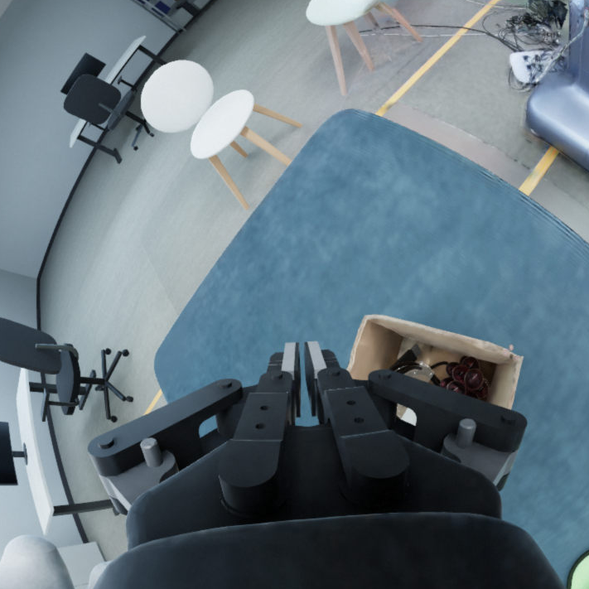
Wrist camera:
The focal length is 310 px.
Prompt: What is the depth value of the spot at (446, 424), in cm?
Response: Looks like 7.9 centimeters.

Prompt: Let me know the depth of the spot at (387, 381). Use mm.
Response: About 102 millimeters.

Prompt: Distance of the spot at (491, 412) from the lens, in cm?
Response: 7.4 centimeters, roughly.

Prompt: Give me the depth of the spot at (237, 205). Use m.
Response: Roughly 1.768 meters.

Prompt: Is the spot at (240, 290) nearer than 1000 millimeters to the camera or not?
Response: Yes

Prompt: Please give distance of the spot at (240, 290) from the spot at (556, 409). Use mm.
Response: About 523 millimeters apart.

